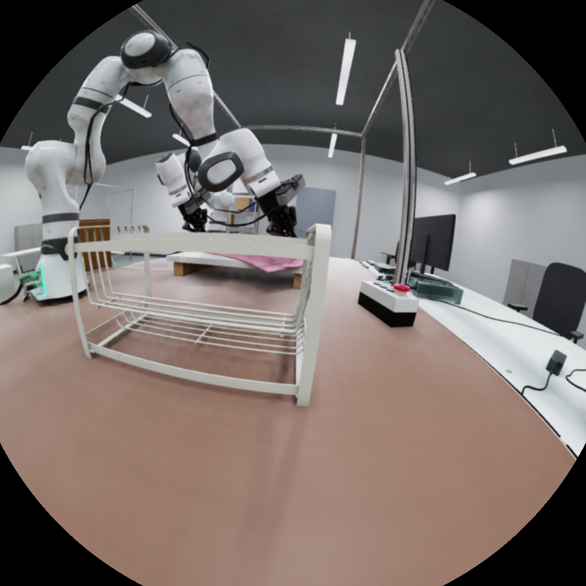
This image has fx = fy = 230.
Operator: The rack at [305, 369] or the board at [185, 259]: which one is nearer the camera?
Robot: I'd say the rack.
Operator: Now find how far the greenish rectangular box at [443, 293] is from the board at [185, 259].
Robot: It comes to 38.3 inches.
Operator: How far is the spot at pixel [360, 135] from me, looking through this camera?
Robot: The spot at pixel [360, 135] sits about 66.1 inches away.
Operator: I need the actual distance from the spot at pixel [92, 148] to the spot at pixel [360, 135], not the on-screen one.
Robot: 81.9 inches or so.
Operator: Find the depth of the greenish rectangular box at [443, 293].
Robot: Roughly 30.6 inches.
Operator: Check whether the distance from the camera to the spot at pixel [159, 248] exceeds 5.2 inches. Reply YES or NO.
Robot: YES.
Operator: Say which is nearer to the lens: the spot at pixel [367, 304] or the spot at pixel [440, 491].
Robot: Closer: the spot at pixel [440, 491]
